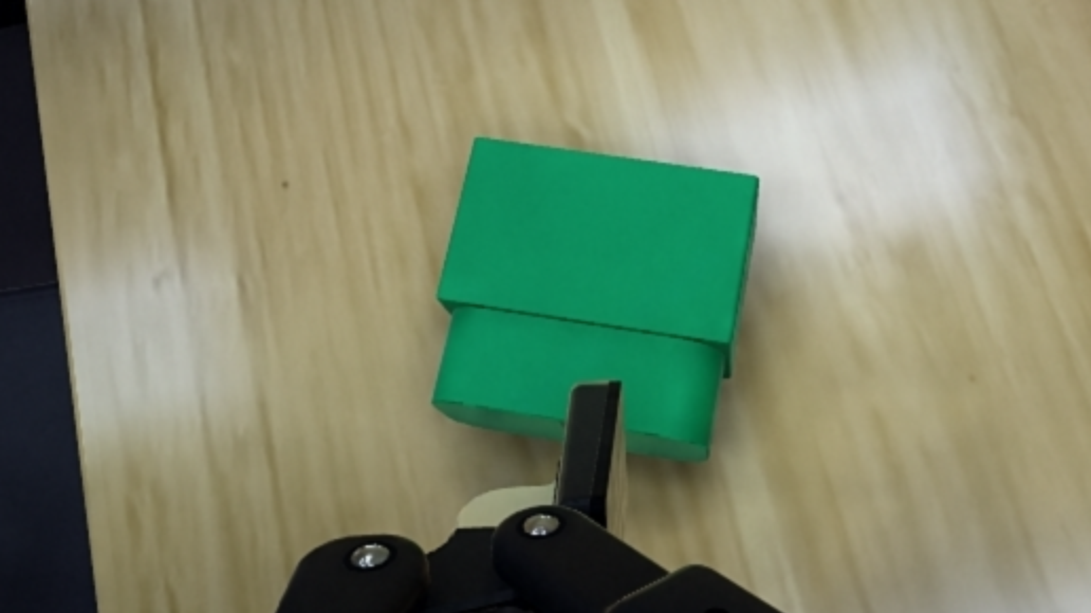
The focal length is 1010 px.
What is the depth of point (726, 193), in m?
0.21
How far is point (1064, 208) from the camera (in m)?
0.24
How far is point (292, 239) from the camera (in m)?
0.25
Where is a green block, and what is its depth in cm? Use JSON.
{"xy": [645, 237], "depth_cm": 21.1}
